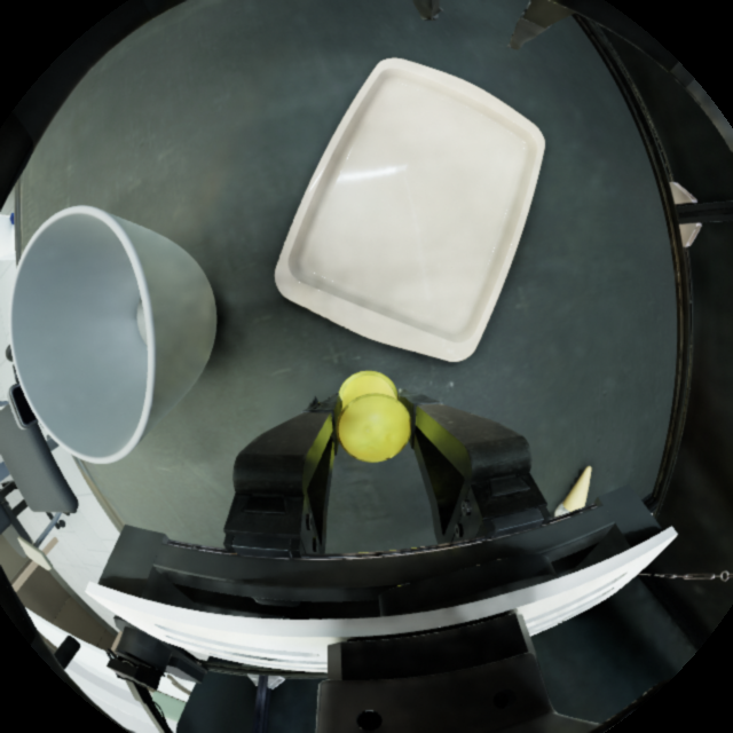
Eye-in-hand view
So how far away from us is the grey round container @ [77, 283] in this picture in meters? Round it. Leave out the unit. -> 0.13
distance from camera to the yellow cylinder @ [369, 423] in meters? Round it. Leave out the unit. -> 0.12
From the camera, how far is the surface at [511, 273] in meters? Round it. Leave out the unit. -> 0.20
